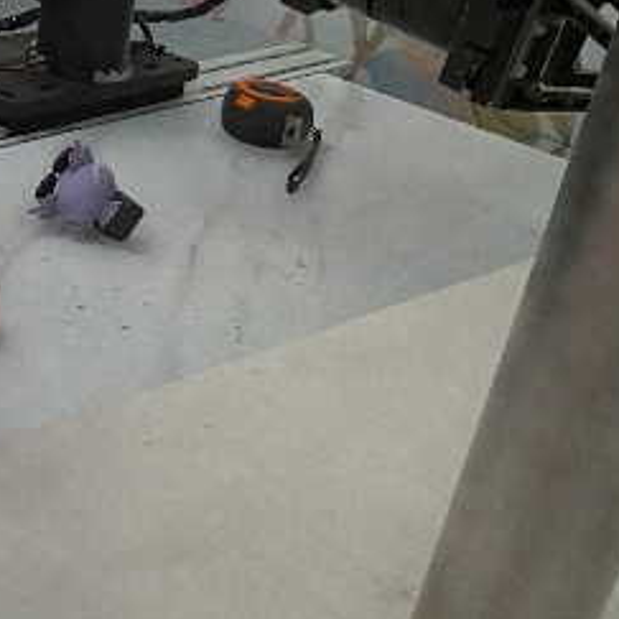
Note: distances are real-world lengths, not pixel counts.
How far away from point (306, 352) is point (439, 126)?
563 millimetres

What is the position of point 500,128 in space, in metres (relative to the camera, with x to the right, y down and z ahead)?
(0.156, -0.149, 1.050)

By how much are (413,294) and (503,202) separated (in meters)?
0.193

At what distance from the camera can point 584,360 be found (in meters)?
0.144

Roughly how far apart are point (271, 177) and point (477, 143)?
0.222 meters

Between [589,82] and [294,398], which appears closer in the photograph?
[294,398]

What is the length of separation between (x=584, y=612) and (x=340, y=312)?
0.476 m

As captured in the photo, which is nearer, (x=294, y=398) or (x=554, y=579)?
(x=554, y=579)

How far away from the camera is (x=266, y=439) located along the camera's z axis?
0.384 metres

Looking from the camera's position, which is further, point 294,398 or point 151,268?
point 151,268

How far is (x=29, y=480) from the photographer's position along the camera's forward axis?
33.7cm

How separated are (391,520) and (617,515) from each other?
211 millimetres

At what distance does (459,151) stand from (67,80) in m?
0.291

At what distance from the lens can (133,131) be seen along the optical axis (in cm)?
81.7

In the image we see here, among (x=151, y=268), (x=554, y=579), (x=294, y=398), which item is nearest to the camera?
(x=554, y=579)

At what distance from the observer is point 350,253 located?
2.316ft

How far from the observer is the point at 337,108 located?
961mm

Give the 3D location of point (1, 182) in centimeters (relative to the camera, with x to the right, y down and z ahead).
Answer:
(-17.3, -7.2, 69.2)

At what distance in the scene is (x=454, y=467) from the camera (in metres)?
0.394

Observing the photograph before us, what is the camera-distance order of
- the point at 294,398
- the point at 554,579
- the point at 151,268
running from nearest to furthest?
the point at 554,579 → the point at 294,398 → the point at 151,268

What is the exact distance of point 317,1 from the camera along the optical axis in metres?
0.671

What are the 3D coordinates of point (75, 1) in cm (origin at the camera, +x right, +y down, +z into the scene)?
(-15.1, -19.8, 79.8)

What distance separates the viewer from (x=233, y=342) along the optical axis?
1.898 ft
